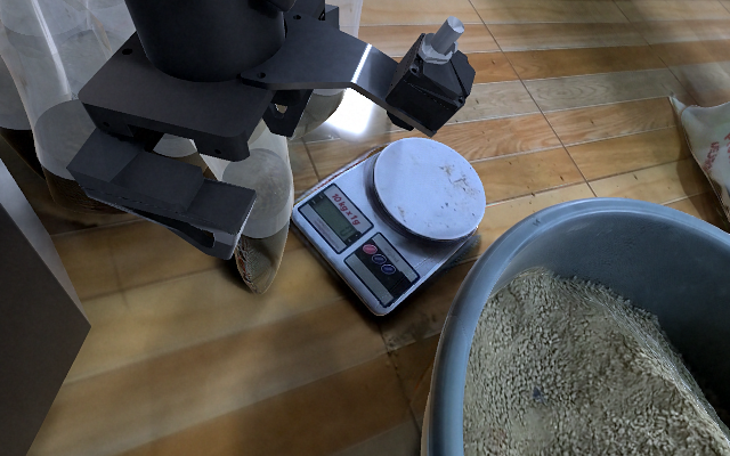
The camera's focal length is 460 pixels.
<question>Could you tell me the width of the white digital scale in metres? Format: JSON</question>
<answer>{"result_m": 0.146}</answer>
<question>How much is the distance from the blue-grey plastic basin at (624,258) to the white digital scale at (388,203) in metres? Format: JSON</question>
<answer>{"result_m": 0.240}</answer>
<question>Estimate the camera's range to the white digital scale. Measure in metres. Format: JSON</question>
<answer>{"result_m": 0.487}</answer>
